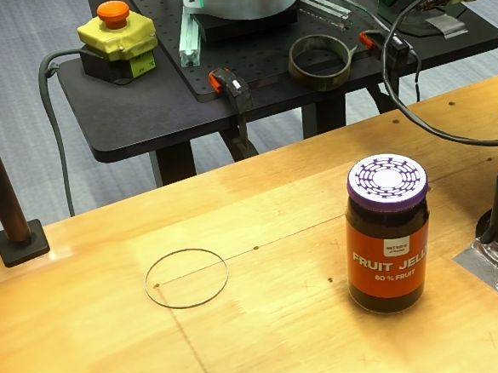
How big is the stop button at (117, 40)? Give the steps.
Physical size ≈ 11.0 cm
Opposite edges: (117, 1), (117, 84)
Size in the image = 84 - 1 = 83 px
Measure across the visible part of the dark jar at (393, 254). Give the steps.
Physical size ≈ 6.9 cm
Opposite edges: (346, 254), (427, 254)
Size in the image = 427 - 346 = 81 px
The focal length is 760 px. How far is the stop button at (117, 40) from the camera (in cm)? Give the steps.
Distance from the camera = focal length × physical size / size in the image = 760 × 11.0 / 83 = 100.7 cm
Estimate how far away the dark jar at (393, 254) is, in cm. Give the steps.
Distance from the camera = focal length × physical size / size in the image = 760 × 6.9 / 81 = 64.7 cm
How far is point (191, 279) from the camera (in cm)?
72.5
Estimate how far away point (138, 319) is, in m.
0.688
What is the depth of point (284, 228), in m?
0.776
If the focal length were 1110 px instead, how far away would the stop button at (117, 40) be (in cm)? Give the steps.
Distance from the camera = focal length × physical size / size in the image = 1110 × 11.0 / 83 = 147.1 cm
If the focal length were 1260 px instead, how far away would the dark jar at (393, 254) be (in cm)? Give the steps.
Distance from the camera = focal length × physical size / size in the image = 1260 × 6.9 / 81 = 107.3 cm
